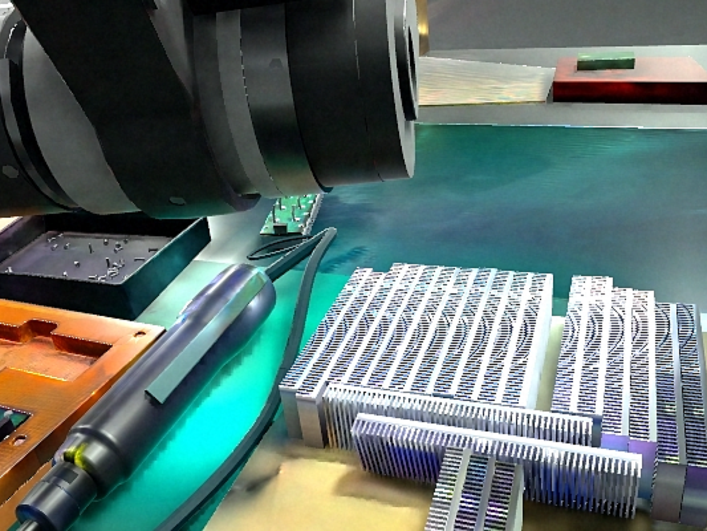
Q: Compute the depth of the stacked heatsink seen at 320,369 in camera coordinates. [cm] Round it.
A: About 50 cm
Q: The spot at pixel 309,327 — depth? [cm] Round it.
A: About 63 cm
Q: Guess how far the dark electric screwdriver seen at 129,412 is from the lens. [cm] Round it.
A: About 48 cm
